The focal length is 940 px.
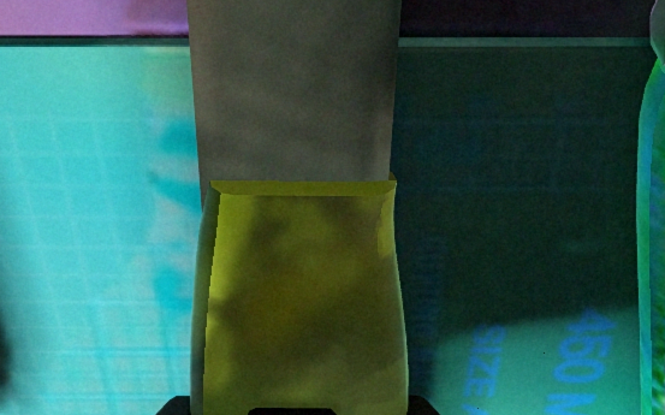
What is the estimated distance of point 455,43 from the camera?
0.103 meters

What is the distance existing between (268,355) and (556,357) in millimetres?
55

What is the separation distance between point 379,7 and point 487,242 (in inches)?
1.97

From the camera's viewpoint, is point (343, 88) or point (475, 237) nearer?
point (343, 88)

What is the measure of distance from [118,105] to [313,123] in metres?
0.032

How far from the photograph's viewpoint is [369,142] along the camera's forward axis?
0.086 m

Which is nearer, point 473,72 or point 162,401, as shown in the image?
point 473,72

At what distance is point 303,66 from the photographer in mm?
82

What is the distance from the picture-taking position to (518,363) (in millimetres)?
136

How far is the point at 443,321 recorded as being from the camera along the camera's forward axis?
13.0 centimetres

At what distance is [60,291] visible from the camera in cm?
12.6

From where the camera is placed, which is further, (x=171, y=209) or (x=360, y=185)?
(x=171, y=209)

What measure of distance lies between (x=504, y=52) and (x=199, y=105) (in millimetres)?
37

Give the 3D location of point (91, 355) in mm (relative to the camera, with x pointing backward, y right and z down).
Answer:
(-134, -35, 21)

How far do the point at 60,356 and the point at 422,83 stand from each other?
0.067 meters

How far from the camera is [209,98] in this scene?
83 millimetres

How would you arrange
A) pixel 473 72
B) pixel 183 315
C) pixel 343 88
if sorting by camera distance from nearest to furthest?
pixel 343 88 < pixel 473 72 < pixel 183 315

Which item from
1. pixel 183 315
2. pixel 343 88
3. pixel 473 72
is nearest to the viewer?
pixel 343 88

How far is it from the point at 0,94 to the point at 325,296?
45 mm

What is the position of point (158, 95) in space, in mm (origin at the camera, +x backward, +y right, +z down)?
(-106, -20, -13)

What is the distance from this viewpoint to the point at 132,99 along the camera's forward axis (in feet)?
0.348

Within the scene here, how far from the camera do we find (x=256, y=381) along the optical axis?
0.324 feet

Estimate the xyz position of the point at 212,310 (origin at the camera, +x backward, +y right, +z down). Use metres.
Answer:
(-0.094, -0.012, 0.010)
